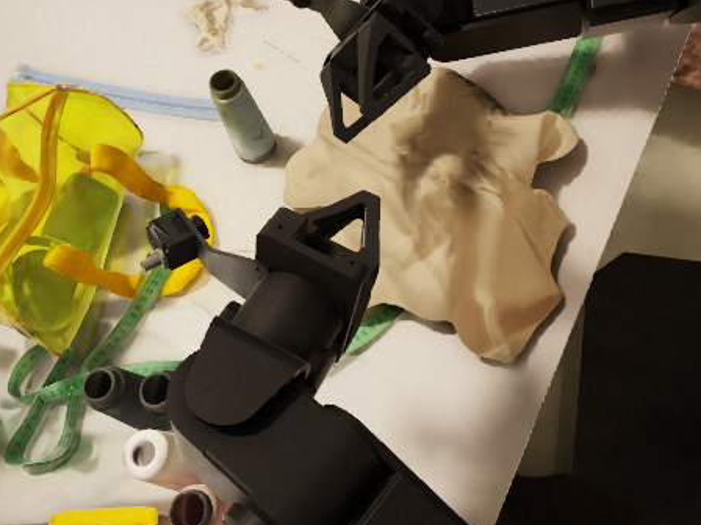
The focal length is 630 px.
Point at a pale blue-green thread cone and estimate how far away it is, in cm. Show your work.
Pixel: (244, 132)
Opposite edges: (224, 125), (258, 107)
Size in pixels = sqrt((258 - 224)**2 + (125 - 107)**2) = 38 px
Physical size ~ 4.1 cm
Distance = focal length * physical size / size in pixels = 630 * 4.1 / 38 = 68.0 cm
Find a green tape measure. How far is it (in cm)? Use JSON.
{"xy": [140, 305], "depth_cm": 66.7}
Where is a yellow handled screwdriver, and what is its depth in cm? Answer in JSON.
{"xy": [108, 516], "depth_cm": 57.1}
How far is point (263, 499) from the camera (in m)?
0.29
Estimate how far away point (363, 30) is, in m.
0.51
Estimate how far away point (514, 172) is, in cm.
61.9
